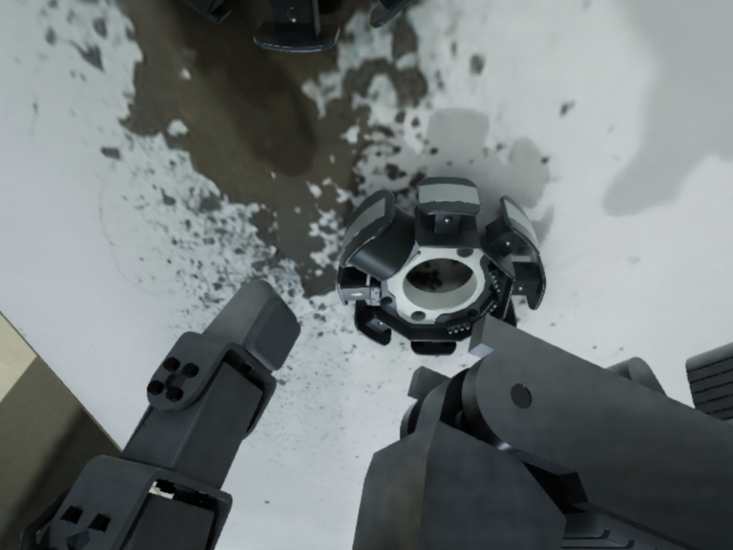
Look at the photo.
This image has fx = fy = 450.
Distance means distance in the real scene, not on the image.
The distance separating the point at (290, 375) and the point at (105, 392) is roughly twelve centimetres.
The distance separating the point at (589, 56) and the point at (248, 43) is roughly eleven centimetres.
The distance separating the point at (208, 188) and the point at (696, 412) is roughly eighteen centimetres.
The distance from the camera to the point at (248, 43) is fifteen centimetres.
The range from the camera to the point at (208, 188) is nineteen centimetres.
